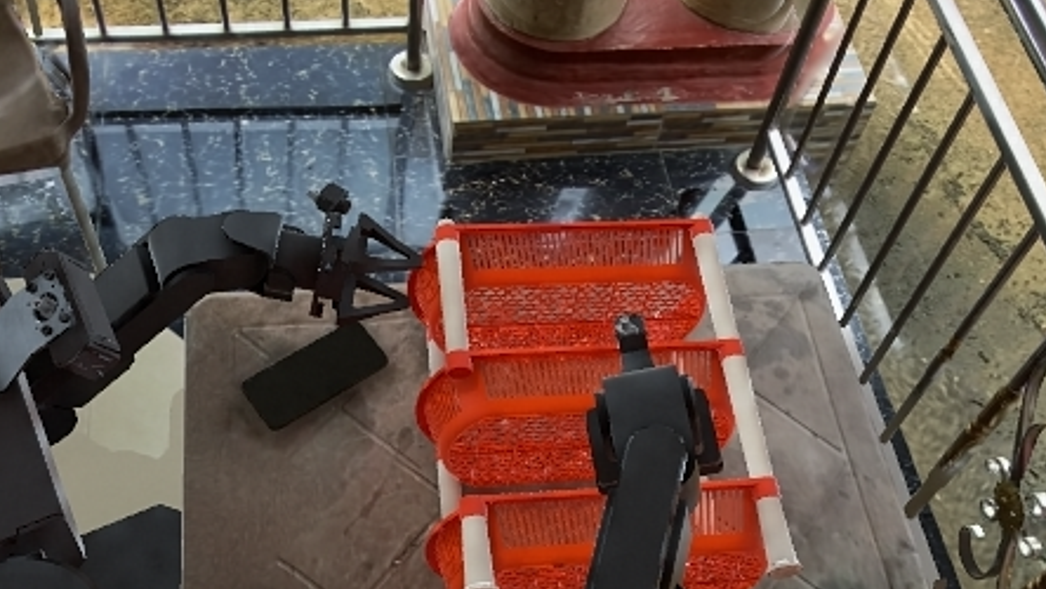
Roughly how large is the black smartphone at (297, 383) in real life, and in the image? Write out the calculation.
Real span ≈ 16.3 cm
Edges: (254, 409), (374, 339)
Apparent span = √((374 − 254)² + (409 − 339)²) = 139 px
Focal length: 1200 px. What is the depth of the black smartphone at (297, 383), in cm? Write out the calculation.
Depth = focal length × real span / apparent span = 1200 × 16.3 / 139 = 140.7 cm
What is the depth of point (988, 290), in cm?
169.4
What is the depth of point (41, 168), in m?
1.847
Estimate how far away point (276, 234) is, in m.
1.206
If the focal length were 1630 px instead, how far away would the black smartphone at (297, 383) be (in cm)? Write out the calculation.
Depth = focal length × real span / apparent span = 1630 × 16.3 / 139 = 191.1 cm
